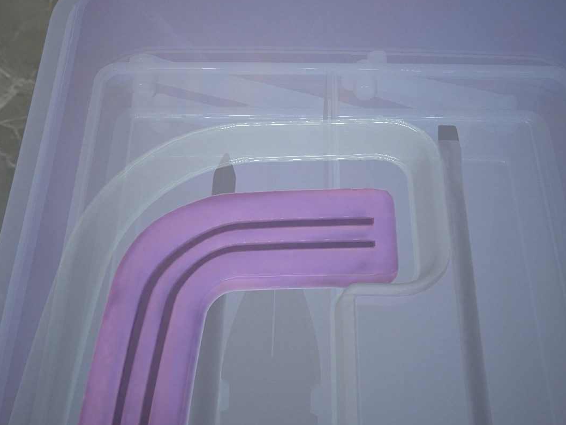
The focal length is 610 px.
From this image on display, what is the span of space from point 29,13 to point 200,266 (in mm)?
243

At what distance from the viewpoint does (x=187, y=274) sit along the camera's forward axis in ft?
0.36

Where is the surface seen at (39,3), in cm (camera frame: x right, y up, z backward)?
(-12.2, 10.4, -30.0)

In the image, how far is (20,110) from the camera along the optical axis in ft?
0.89

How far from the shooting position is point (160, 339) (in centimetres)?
10.4

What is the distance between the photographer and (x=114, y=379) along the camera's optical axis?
0.10 m

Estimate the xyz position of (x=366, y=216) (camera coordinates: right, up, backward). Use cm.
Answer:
(1.5, -0.1, -11.3)

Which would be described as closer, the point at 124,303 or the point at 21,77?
the point at 124,303

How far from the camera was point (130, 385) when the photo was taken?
0.10 m

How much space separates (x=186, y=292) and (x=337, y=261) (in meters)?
0.03

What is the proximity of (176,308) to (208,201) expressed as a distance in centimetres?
2.1

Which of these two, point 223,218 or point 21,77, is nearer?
point 223,218

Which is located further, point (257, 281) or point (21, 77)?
point (21, 77)

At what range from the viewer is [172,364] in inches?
4.00

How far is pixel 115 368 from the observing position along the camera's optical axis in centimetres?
10.2

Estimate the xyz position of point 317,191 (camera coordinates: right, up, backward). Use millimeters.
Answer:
(6, 4, -115)

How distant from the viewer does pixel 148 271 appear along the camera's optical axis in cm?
10.9

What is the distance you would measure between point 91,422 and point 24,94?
21.7 cm

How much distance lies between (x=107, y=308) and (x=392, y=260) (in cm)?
5.1

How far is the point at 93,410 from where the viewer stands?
99 mm
